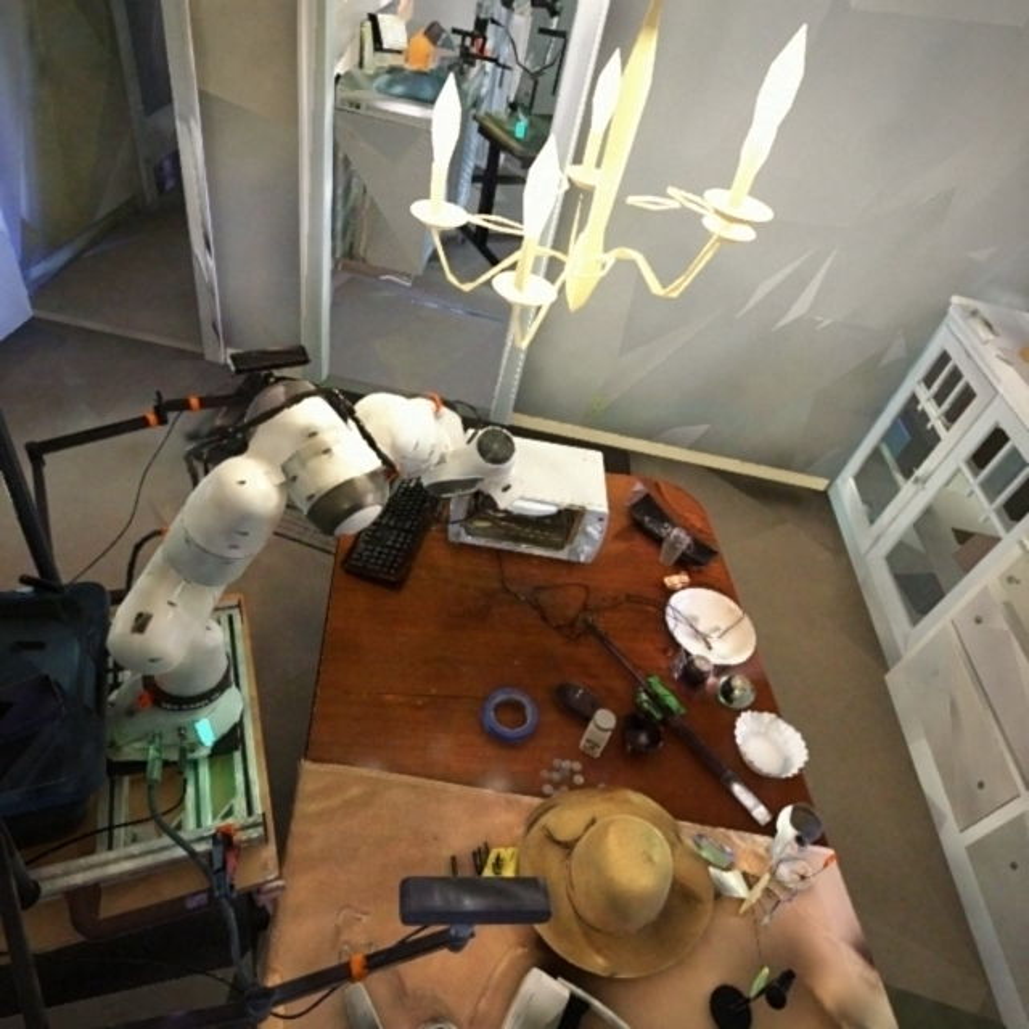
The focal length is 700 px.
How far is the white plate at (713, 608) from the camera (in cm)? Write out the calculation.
Physical size ≈ 22.2 cm
Opposite edges: (676, 593), (744, 660)
Size in the image = sqrt((744 - 676)^2 + (660 - 593)^2) = 95 px
Depth = focal length * physical size / size in the image = 700 * 22.2 / 95 = 163.6 cm
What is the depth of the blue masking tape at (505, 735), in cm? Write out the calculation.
Physical size ≈ 10.7 cm
Opposite edges: (490, 696), (528, 734)
Size in the image = sqrt((528 - 490)^2 + (734 - 696)^2) = 54 px
Depth = focal length * physical size / size in the image = 700 * 10.7 / 54 = 138.7 cm
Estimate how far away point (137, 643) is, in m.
0.915
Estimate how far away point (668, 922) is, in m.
1.199
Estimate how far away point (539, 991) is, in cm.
101.5
